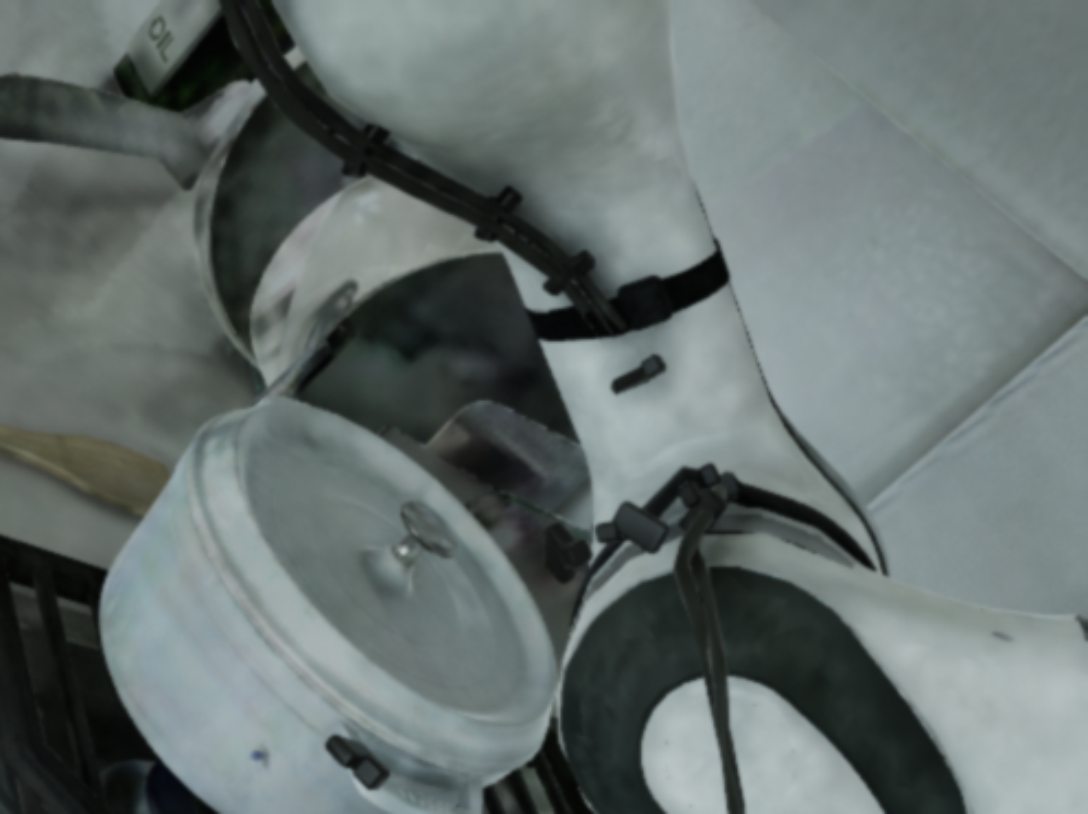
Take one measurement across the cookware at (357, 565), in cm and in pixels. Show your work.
Physical size ≈ 23.5 cm
Endpoints: (211, 420), (539, 747)
Size in pixels = √((539 - 211)² + (747 - 420)²) = 463 px
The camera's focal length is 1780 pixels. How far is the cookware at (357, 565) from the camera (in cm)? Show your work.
Depth = focal length · physical size / size in pixels = 1780 · 23.5 / 463 = 90.3 cm
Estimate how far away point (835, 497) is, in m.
0.565
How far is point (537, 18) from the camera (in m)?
0.436
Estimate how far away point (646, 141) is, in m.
0.519
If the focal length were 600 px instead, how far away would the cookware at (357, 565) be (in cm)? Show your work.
Depth = focal length · physical size / size in pixels = 600 · 23.5 / 463 = 30.5 cm
